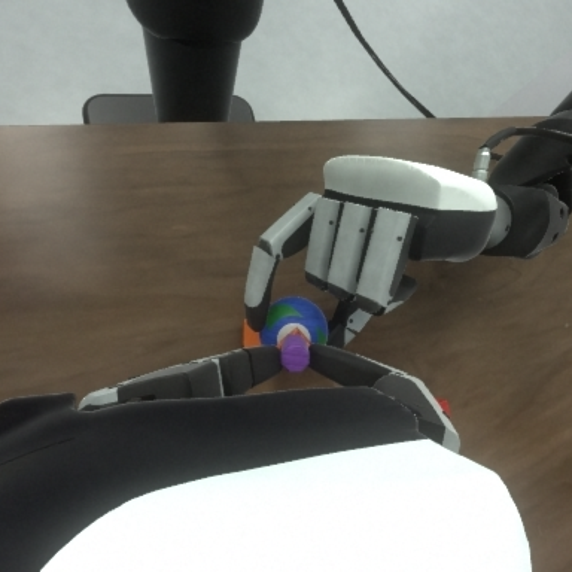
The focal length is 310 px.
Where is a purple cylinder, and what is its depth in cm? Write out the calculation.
Location: (291, 361)
Endpoints: (295, 335), (295, 372)
Size in pixels = 372 - 335 = 37 px
Physical size ≈ 2.0 cm
Depth = focal length × physical size / size in pixels = 310 × 2.0 / 37 = 16.8 cm
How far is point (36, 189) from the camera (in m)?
0.248
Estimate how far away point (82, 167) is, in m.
0.261
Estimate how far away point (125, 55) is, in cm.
107.7
